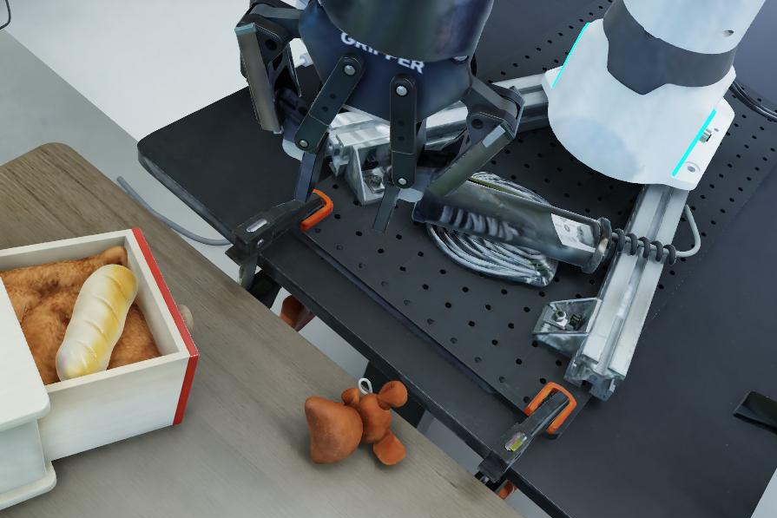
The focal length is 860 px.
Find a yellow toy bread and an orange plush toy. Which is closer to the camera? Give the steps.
Yellow toy bread: at (83, 333), depth ≈ 53.1 cm
Orange plush toy: at (338, 422), depth ≈ 60.1 cm
Compare the depths: 53.1 < 60.1
Answer: yellow toy bread
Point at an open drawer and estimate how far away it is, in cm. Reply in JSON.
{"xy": [136, 396], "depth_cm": 55.5}
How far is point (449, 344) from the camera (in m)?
0.70
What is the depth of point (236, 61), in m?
1.96
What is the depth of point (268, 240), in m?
0.69
